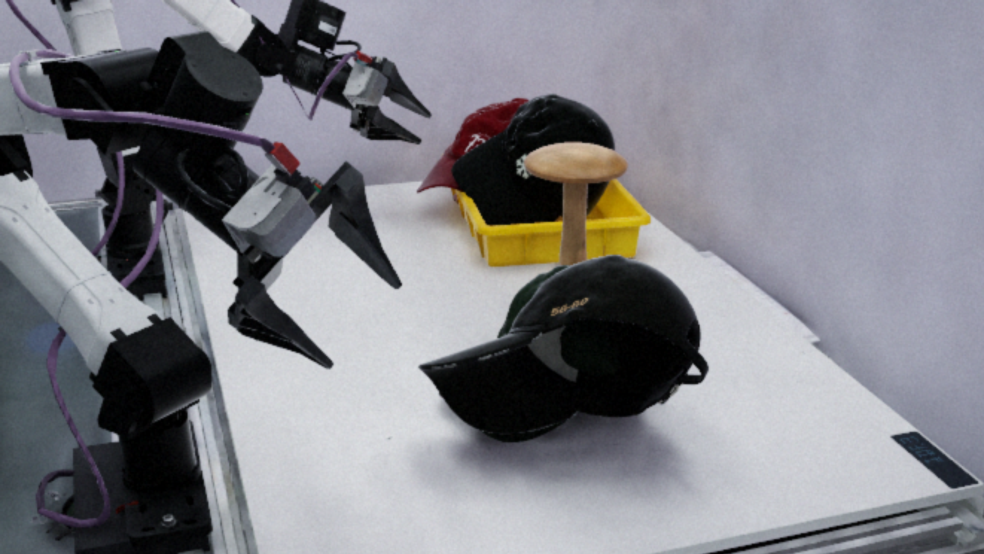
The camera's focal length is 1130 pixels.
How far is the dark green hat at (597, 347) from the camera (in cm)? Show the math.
Real size ≈ 6.2 cm
Edge pixels: (561, 347), (620, 347)
Size in the image = 620 - 561 = 59 px
Distance from the camera = focal length × real size / size in the image = 1130 × 6.2 / 59 = 118.7 cm
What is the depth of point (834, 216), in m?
1.356
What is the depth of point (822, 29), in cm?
131.3
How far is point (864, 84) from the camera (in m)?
1.251
